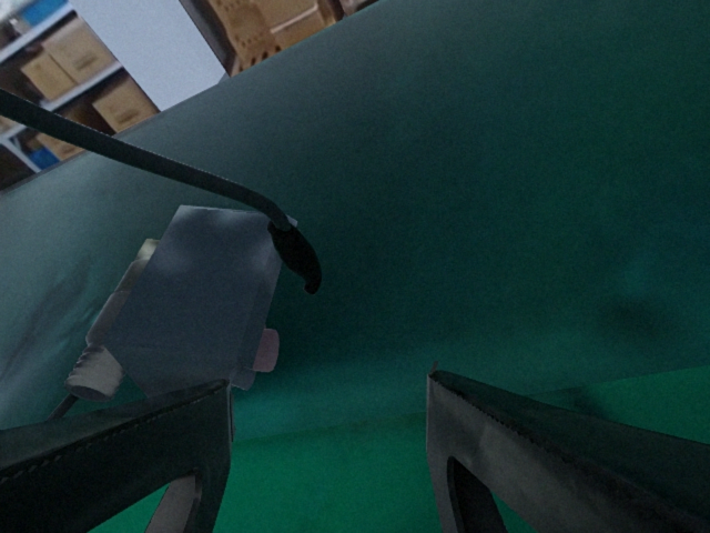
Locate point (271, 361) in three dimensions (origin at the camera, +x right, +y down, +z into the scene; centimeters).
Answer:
(-4.3, 4.8, 21.0)

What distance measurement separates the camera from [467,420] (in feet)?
0.177

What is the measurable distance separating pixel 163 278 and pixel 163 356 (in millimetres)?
38

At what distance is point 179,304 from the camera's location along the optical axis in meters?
0.179

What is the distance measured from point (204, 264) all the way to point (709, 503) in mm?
194

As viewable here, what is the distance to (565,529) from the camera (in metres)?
0.032

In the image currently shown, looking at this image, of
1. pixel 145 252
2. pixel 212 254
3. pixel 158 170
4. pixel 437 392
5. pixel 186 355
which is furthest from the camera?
pixel 145 252

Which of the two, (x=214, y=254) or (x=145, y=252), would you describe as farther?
(x=145, y=252)

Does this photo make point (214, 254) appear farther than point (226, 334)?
Yes

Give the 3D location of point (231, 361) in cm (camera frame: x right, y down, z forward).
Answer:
(-5.0, 3.8, 16.6)

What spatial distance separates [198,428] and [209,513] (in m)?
0.017

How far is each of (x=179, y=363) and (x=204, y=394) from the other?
11.9cm

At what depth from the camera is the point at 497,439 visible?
0.145 ft

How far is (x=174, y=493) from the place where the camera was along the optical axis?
0.218 ft

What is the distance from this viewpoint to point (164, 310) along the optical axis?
0.580ft

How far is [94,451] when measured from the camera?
0.039 m

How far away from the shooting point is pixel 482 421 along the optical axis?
49 millimetres
